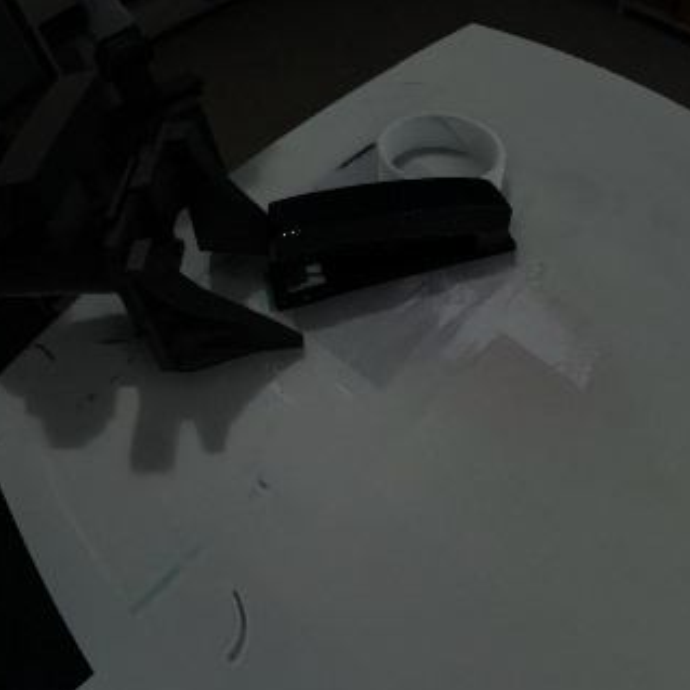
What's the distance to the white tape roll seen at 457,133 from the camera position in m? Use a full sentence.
The depth of the white tape roll seen at 457,133 is 0.378 metres.
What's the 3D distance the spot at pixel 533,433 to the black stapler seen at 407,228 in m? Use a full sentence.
The Euclidean distance from the spot at pixel 533,433 to the black stapler seen at 407,228 measures 0.137 metres.
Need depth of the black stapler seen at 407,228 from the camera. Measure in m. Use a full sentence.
Seen from the camera, the black stapler seen at 407,228 lies at a depth of 0.289 metres.
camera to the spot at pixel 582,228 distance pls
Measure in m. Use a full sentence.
Measured from the camera, the spot at pixel 582,228 is 0.335 metres away.
